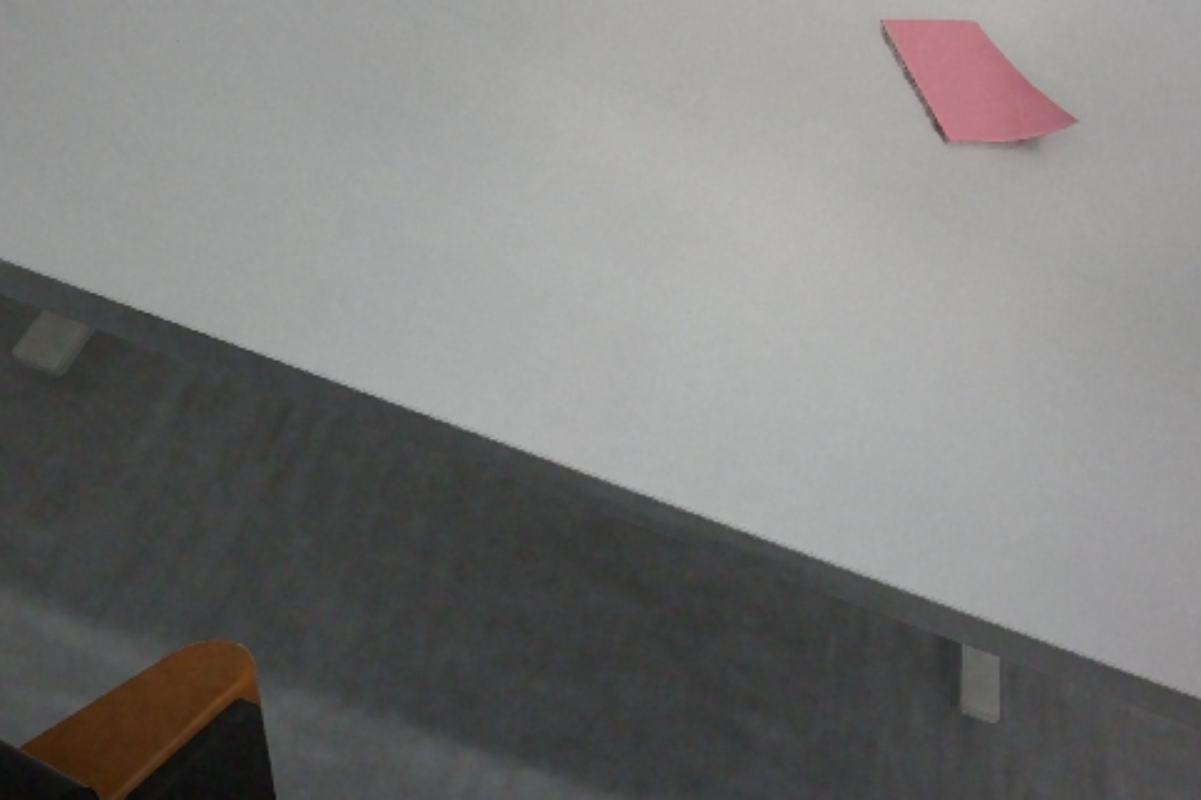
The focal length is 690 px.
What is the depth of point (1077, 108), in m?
0.285
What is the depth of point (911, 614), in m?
0.196
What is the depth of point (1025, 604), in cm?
18.7
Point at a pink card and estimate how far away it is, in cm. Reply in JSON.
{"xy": [941, 63], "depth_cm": 27.6}
